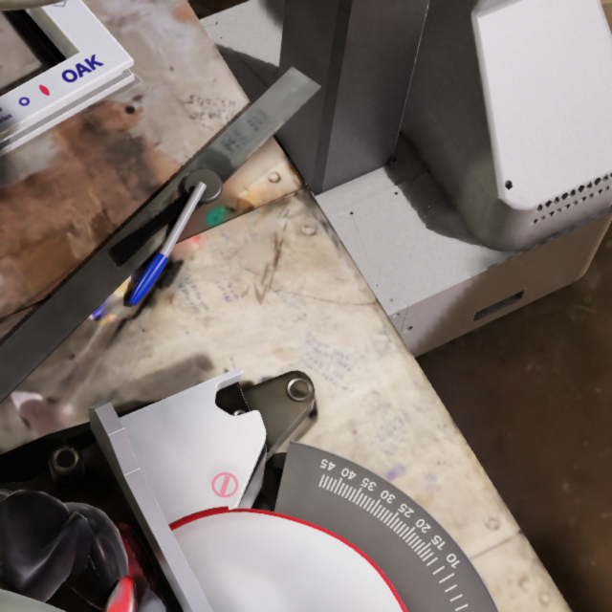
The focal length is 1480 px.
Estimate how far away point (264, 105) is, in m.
1.30
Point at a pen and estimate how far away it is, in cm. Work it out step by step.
Location: (187, 207)
Opposite edges: (163, 255), (203, 182)
Size in the image = sqrt((203 - 163)^2 + (255 - 182)^2) = 83 px
True size ≈ 7.1 cm
Distance = focal length * true size / size in the image = 1480 * 7.1 / 83 = 126.6 cm
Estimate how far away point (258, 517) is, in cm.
105.0
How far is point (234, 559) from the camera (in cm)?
103.5
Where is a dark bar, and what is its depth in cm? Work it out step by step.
Location: (123, 247)
Opposite edges: (111, 250), (218, 175)
Size in the image = sqrt((218 - 111)^2 + (250 - 175)^2) = 131 px
True size ≈ 11.4 cm
Distance = focal length * true size / size in the image = 1480 * 11.4 / 131 = 128.8 cm
